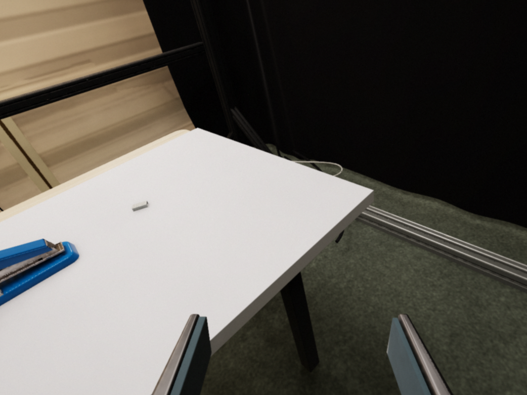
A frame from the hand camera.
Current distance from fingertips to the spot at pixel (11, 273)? 44.9 cm
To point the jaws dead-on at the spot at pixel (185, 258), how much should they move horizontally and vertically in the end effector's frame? left 14.0 cm / down 12.0 cm
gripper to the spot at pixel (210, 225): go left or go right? left
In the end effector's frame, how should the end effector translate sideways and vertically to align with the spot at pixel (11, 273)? left 36.5 cm / down 13.6 cm
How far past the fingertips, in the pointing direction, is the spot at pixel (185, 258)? 23.4 cm
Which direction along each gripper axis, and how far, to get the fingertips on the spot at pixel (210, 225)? left 11.9 cm / down 10.2 cm / forward 29.2 cm
